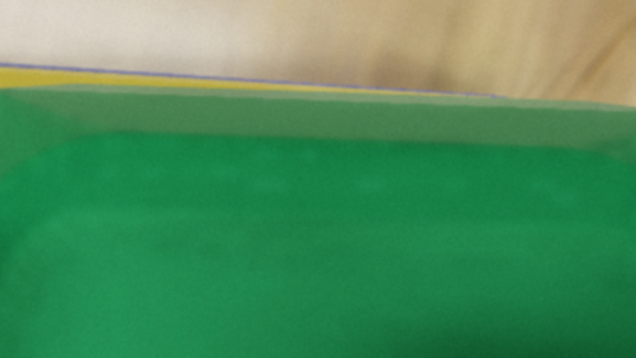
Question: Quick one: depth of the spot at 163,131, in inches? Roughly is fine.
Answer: approx. 3 inches

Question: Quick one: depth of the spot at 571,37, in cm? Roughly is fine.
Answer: approx. 21 centimetres

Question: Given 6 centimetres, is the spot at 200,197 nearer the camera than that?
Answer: no

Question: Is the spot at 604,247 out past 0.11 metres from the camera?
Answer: no

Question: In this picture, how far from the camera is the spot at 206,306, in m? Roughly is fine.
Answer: approx. 0.07 metres

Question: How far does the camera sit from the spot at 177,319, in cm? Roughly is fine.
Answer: approx. 7 centimetres

